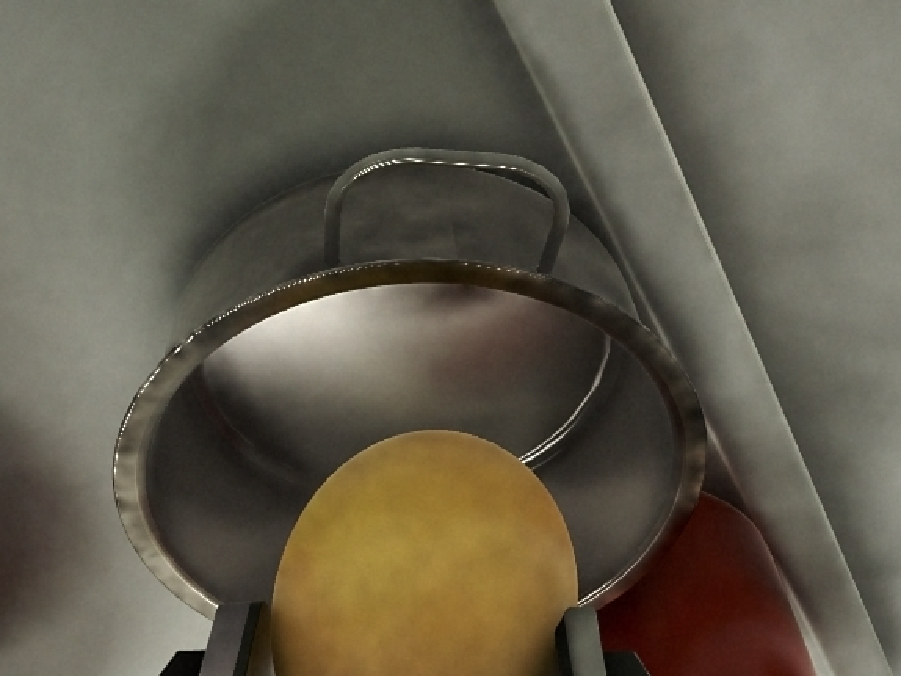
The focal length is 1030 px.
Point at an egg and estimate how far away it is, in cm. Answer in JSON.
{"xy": [444, 527], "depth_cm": 13.6}
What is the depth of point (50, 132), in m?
0.166
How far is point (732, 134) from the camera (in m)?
0.182
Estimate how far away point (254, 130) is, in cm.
16.9
